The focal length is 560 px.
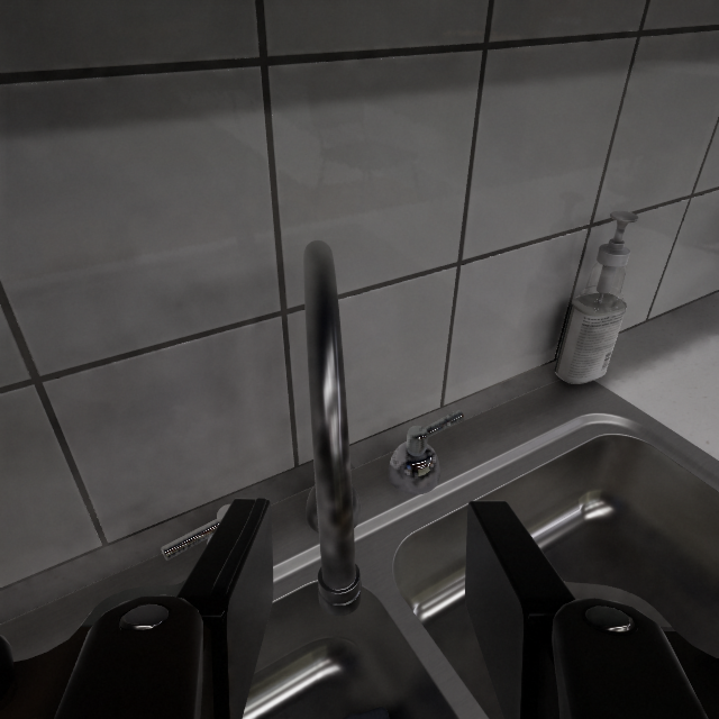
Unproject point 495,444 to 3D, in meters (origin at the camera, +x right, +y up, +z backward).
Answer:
(0.159, -0.099, -0.647)

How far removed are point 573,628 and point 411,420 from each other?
2.065 ft

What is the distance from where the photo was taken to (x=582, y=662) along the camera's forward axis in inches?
2.14

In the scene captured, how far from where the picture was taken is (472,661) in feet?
1.89

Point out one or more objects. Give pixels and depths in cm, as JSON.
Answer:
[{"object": "faucet spout", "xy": [329, 474], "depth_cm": 24.6}, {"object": "soap pump bottle", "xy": [591, 339], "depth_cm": 69.5}, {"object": "faucet handle", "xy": [188, 539], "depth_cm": 46.5}]

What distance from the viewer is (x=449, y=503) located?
0.59 m

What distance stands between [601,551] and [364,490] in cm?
32.2

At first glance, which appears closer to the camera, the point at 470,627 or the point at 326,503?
the point at 326,503

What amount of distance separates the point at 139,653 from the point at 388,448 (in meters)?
0.60

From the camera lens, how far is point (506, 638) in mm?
78

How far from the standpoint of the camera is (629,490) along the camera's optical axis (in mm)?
706

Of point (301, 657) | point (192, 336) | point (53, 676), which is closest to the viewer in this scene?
point (53, 676)

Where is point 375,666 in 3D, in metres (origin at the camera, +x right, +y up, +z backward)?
(0.016, -0.300, -0.543)

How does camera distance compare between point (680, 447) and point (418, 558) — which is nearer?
point (418, 558)

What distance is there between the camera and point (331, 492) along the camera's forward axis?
0.25 m

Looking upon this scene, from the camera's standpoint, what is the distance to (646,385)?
0.75m

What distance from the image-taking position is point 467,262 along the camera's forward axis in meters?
0.59
